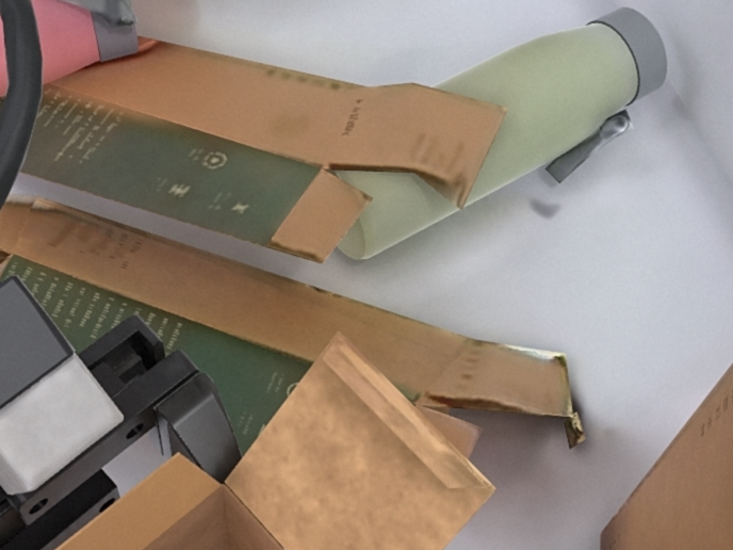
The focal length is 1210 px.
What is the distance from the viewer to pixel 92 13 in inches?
24.24

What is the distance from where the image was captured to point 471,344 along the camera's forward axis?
1.944 ft

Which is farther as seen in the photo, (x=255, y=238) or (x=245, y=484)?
(x=255, y=238)

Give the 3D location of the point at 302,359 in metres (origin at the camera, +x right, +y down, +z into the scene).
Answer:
(-0.029, 0.039, 0.549)

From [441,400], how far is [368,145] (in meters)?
0.13

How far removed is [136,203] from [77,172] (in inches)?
1.60

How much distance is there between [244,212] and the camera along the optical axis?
554 mm

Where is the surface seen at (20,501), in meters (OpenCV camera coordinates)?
(-0.101, 0.066, 0.348)

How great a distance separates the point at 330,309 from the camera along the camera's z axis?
592mm

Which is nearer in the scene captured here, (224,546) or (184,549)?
(184,549)

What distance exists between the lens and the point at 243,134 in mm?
589

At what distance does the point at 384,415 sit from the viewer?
299 mm

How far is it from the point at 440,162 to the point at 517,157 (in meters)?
0.05

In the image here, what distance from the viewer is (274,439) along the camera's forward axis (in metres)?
0.33

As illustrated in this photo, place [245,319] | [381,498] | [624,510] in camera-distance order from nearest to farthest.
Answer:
[381,498]
[624,510]
[245,319]

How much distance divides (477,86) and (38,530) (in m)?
0.32

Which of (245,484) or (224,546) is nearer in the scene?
(245,484)

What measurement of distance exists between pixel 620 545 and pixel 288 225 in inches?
7.97

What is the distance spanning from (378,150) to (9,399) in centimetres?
31.7

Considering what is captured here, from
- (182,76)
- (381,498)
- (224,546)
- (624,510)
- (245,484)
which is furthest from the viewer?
(182,76)

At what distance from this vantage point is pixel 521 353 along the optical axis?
1.944ft

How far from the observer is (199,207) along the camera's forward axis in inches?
22.00

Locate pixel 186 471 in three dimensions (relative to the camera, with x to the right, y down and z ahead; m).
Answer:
(-0.049, 0.053, 0.325)
